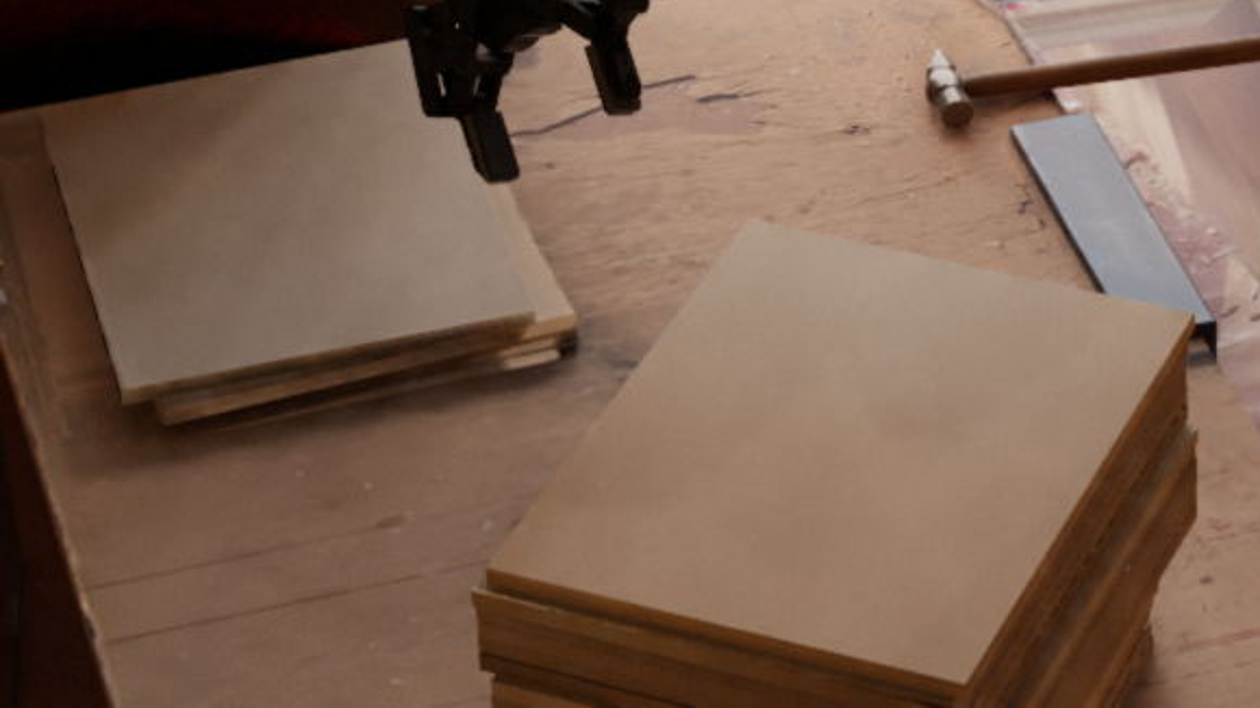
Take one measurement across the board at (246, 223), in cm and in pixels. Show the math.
True size ≈ 24.7 cm
Edges: (78, 256), (479, 178)
Size in pixels = √((479 − 78)² + (256 − 178)²) = 409 px
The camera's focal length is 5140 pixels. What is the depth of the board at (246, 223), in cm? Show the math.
Depth = focal length × true size / size in pixels = 5140 × 24.7 / 409 = 310.4 cm
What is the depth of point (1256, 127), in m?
3.413
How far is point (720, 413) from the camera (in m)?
2.581
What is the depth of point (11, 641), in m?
2.981
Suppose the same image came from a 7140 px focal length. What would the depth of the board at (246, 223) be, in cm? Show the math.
Depth = focal length × true size / size in pixels = 7140 × 24.7 / 409 = 431.2 cm
